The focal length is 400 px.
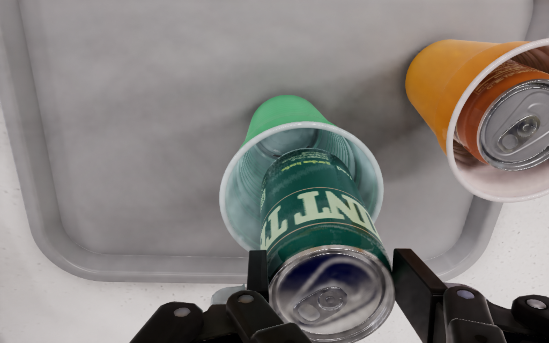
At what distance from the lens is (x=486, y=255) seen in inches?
15.96

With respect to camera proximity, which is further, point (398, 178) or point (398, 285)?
point (398, 178)

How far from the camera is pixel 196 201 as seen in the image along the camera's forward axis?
356 millimetres

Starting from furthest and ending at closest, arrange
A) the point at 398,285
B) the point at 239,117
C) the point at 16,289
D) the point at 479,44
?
the point at 16,289 > the point at 239,117 > the point at 479,44 > the point at 398,285

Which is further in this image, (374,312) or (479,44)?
(479,44)

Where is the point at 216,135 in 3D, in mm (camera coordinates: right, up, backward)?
(-48, 30, -329)

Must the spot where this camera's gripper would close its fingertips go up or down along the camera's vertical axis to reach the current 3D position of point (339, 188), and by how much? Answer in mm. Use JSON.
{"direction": "up", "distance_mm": 33}

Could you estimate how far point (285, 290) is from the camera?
0.540 ft

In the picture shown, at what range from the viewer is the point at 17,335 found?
420 millimetres

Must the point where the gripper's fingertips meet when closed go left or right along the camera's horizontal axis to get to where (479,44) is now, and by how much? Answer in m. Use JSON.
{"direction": "right", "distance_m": 0.105}

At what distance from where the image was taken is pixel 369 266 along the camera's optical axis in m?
0.161

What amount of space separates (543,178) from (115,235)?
0.337 meters

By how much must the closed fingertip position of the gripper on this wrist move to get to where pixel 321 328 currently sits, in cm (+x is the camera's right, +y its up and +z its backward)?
(-0.2, -2.7, -0.3)

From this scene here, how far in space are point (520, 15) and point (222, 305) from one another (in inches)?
12.21

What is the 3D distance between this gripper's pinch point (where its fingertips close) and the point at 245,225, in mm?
86

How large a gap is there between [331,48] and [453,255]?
0.236 metres

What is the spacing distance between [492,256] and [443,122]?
247 millimetres

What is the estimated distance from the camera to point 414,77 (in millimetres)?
292

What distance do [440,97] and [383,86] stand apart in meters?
0.090

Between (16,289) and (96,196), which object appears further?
(16,289)

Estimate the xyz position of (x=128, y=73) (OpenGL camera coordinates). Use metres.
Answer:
(-0.111, 0.075, -0.304)

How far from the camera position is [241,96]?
316 mm

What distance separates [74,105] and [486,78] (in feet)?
0.949

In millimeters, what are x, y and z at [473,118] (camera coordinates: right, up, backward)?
(111, 29, -222)

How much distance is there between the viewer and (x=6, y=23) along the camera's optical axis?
275 millimetres

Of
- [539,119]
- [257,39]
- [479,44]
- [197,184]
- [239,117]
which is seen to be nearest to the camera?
[539,119]

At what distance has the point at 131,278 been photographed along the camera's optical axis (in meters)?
0.370
